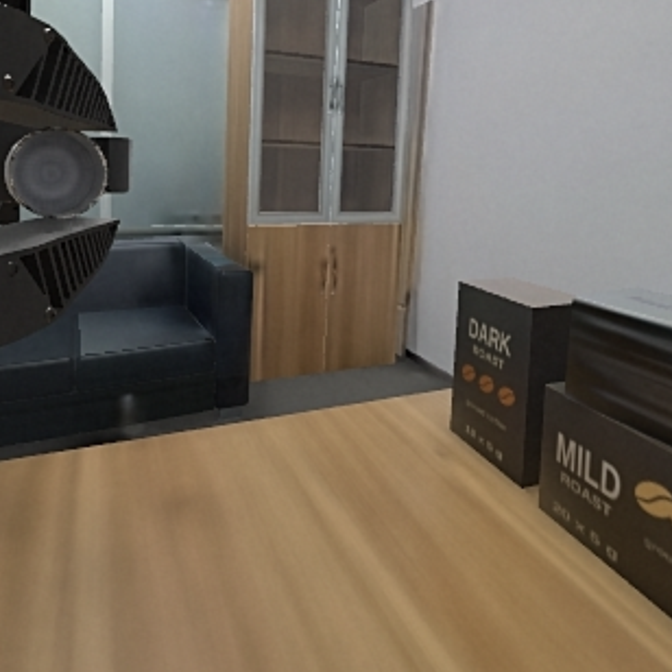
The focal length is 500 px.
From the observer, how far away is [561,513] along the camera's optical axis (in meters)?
0.448

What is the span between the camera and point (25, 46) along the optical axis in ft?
0.329

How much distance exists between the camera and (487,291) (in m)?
0.482

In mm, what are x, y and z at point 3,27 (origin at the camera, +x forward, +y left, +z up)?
(92, 78, 73)

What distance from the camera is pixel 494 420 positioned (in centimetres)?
50.6

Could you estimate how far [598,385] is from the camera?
390 millimetres

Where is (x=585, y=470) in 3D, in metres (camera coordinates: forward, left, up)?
(0.417, -0.170, -0.071)

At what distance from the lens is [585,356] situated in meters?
0.393

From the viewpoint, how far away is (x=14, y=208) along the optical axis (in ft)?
1.091

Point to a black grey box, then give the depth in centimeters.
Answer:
(649, 354), 35.4 centimeters

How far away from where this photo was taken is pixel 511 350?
0.468 m
